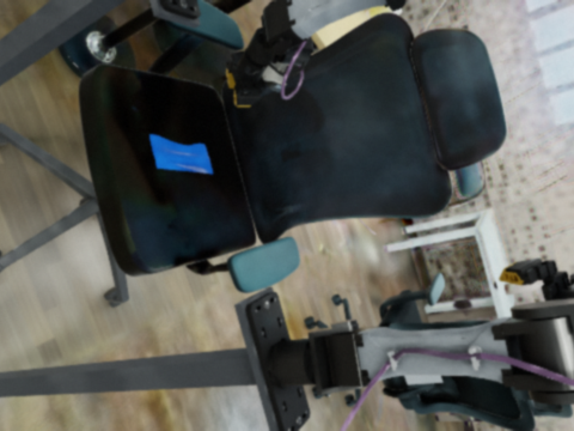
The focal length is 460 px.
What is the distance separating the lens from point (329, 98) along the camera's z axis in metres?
1.246

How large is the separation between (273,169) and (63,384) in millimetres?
724

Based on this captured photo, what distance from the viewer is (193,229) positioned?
1165 millimetres

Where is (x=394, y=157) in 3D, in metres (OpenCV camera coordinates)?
(0.291, -0.158, 1.220)

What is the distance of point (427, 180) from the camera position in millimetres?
1184

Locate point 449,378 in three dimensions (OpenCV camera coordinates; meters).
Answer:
(0.750, 0.754, 2.059)

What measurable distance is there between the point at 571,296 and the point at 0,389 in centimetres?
115.9

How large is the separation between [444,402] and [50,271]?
178.1cm

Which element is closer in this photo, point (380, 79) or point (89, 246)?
point (380, 79)

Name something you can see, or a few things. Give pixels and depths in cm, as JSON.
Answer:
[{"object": "blue cloth", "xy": [195, 153], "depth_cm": 124.0}]

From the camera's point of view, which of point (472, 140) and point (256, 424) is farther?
point (256, 424)

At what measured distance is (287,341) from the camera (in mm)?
655

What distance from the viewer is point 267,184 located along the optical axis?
1338 millimetres

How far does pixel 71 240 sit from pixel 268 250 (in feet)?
2.657

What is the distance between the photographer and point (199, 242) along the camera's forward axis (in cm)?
116.8

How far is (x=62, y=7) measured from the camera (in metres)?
0.759

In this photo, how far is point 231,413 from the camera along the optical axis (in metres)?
1.916

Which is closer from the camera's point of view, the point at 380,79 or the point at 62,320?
the point at 380,79
